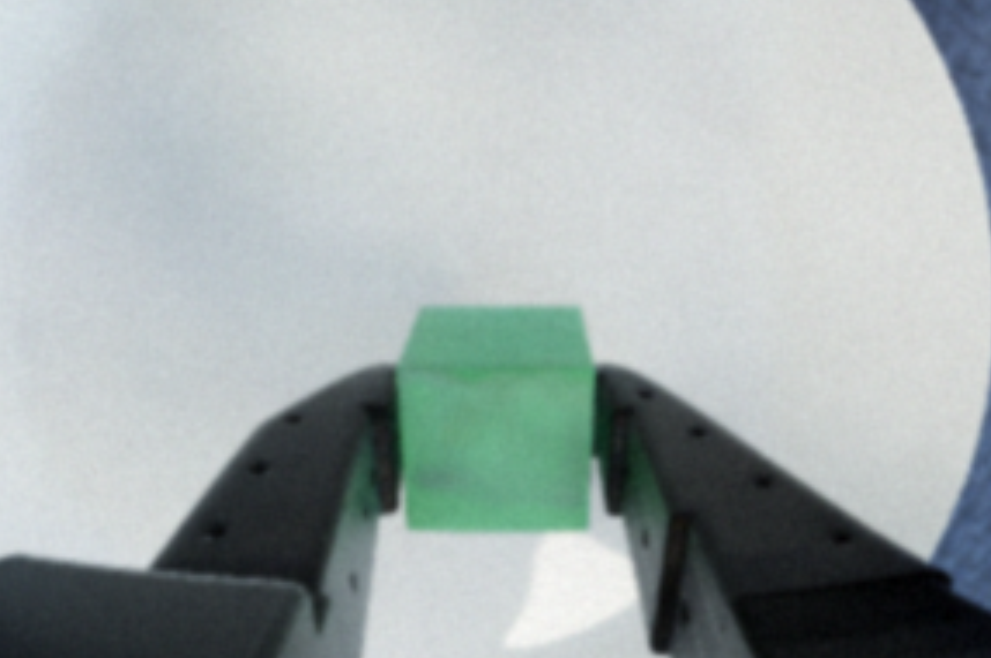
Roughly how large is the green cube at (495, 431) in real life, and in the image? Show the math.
Actual size ≈ 2.7 cm
Endpoints: (495, 305), (495, 533)
Size in pixels = 533 - 305 = 228 px
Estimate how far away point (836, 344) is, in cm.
13.6
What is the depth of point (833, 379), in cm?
13.8
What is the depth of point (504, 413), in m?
0.078
